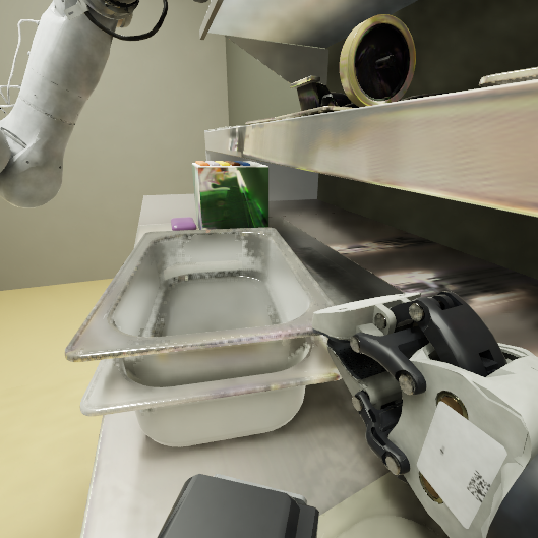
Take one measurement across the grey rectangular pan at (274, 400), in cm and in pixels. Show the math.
True size ≈ 14.9 cm
Edges: (80, 410), (328, 382)
Size in the image = √((328 − 80)² + (410 − 382)²) = 250 px
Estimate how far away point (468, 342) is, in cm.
12.0
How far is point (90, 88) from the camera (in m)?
0.529
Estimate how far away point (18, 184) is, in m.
0.520
